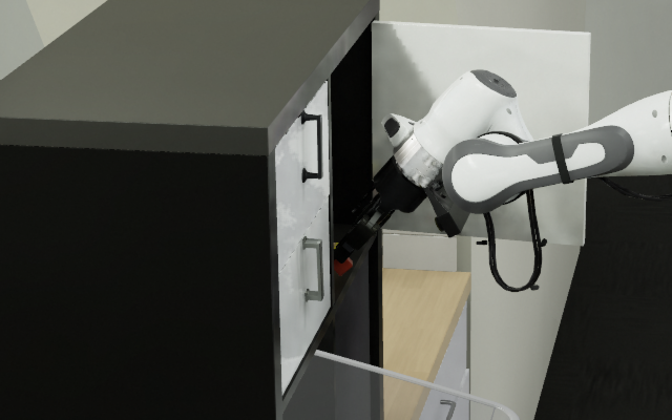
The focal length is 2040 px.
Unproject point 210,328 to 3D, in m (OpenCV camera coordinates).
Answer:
(-0.154, 0.145, 2.503)

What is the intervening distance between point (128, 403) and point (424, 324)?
1.359m

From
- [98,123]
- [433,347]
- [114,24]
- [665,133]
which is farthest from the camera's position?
[433,347]

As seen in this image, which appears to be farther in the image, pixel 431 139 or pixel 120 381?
pixel 431 139

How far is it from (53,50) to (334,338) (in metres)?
0.566

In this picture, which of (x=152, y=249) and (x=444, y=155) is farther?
(x=444, y=155)

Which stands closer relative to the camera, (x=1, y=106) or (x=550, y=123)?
(x=1, y=106)

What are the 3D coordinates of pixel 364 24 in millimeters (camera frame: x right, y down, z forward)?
(43, -273, 3004)

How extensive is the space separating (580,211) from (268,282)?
2.489 ft

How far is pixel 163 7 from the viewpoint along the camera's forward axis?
118.47 inches

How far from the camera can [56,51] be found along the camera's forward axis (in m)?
2.767

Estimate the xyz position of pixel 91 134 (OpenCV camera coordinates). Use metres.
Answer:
(-0.294, -0.090, 2.451)

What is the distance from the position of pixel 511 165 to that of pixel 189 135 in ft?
1.575

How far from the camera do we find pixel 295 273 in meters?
2.622

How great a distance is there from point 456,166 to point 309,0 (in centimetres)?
46.6

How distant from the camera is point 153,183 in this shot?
2.456 meters

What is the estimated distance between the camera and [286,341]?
8.478 ft

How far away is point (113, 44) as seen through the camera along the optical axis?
280.1 cm

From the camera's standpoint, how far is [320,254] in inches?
104.40

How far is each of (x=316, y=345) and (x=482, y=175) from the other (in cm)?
32.7

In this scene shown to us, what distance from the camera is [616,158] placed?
2.645 metres

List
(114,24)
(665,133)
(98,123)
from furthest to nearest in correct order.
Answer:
(114,24), (665,133), (98,123)

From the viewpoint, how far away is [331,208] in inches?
111.35
